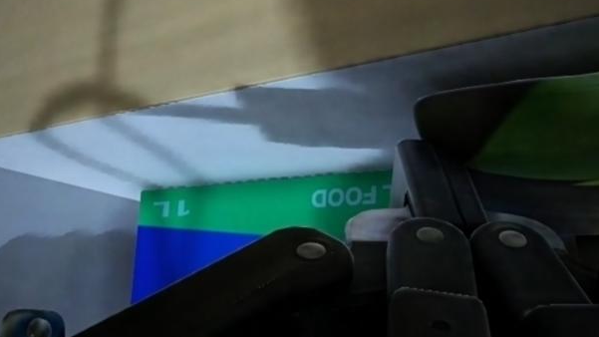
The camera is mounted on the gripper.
**Question:** The spot at x=40, y=319 is how far from the camera? Don't use digits.
**Answer:** twenty-six centimetres

**Question:** Estimate the distance that separates the spot at x=555, y=247 and the spot at x=40, y=319. Don't use digits.
**Answer:** eighteen centimetres

**Question:** Along the viewing direction, how far away is the spot at x=554, y=322? Don't use digits.
**Answer:** ten centimetres

**Question:** How far would I have to move to get from the spot at x=239, y=258 to the spot at x=414, y=296 in a straight line? Don't use digits.
**Answer:** three centimetres

**Question:** The spot at x=555, y=247 or the spot at x=414, y=296: which one is farther away from the camera?
**Answer:** the spot at x=555, y=247

**Question:** So how far away from us is the spot at x=239, y=258 in this picture? Don't use digits.
**Answer:** twelve centimetres

**Question:** The spot at x=577, y=104 — depth? Don't use digits.
**Answer:** fifteen centimetres

